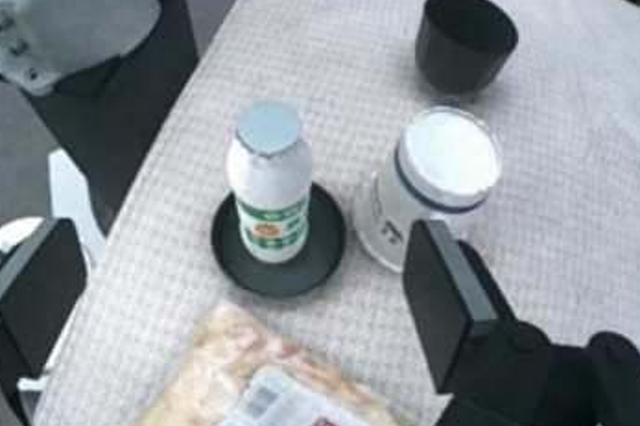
**Question:** Give me the range from the camera to the black round container located at 458,39.
**Answer:** 33.3 cm

**Question:** I need to center on the black round container located at 458,39. Shift left or right?
**Answer:** Right

**Question:** What's the spacing between the jaw tips and the point at 353,183?
**Answer:** 19.1 cm

**Question:** Advance the TCP 10 cm along its approach direction: would it remain short of the point at 402,397? Return a boolean.
**Answer:** False

**Question:** How far does the hand need to go straight ahead to be even with the point at 318,102?
**Answer:** 22.5 cm

**Question:** how to center the jaws on the point at 402,397? left or right, up or down, how much
**Answer:** Right: 8.2 cm, down: 15.1 cm

**Question:** The point at 318,102, relative to the gripper: left side or right side?
**Answer:** Right

